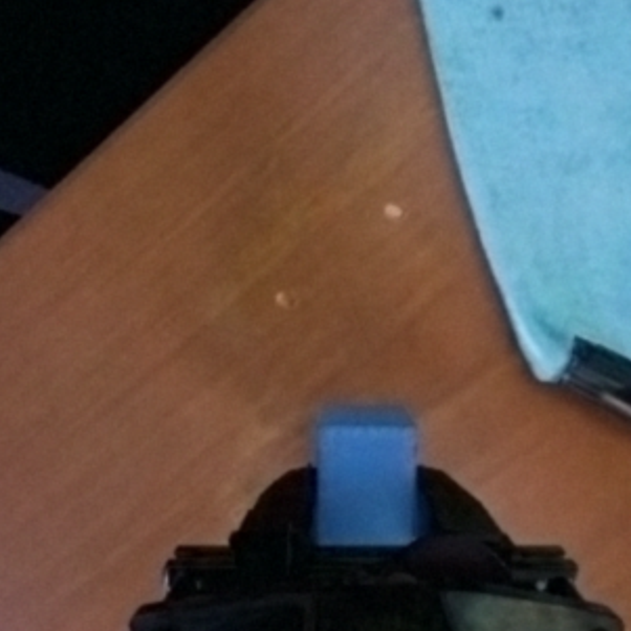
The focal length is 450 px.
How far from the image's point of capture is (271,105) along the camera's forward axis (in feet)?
0.602

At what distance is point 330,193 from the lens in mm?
182

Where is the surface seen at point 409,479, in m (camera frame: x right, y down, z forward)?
(0.029, 0.051, 0.127)

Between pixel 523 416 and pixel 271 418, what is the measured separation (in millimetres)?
104

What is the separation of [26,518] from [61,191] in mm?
135

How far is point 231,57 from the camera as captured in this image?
0.605ft

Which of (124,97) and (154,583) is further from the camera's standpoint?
(124,97)

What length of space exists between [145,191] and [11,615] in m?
0.197

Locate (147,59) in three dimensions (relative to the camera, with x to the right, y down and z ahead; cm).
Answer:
(-13.6, -19.8, 46.1)

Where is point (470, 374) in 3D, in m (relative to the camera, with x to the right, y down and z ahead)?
(0.064, 0.027, 0.178)

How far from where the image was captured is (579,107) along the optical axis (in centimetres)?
17.4

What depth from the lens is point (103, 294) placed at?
188mm

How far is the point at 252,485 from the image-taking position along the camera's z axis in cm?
18.4

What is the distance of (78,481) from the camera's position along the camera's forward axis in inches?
7.44

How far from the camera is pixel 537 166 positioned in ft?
0.574

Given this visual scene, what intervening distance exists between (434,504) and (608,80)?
158mm

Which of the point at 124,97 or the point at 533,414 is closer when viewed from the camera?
the point at 533,414

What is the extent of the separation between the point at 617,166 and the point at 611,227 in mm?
20

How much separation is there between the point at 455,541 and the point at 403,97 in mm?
152

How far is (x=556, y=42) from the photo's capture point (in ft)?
0.574

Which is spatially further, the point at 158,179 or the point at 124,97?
the point at 124,97
